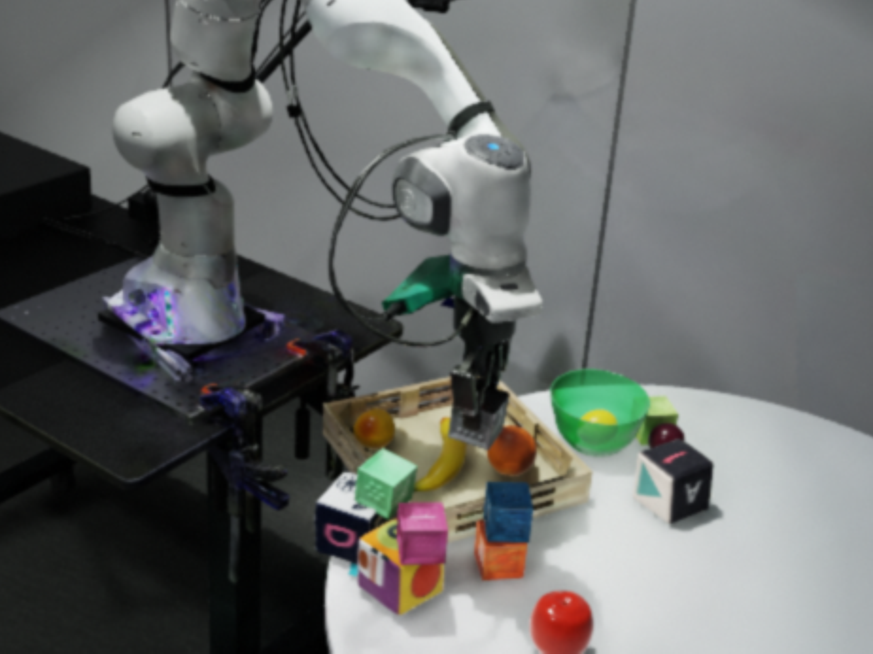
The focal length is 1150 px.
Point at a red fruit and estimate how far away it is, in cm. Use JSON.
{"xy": [565, 613], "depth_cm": 131.8}
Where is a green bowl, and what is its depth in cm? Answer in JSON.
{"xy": [599, 386], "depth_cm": 179.7}
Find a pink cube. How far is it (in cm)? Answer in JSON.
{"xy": [427, 532], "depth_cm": 134.0}
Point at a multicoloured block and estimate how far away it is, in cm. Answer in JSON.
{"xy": [392, 585], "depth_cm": 137.9}
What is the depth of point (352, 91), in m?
2.806
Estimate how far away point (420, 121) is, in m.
2.753
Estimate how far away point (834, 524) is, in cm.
162.0
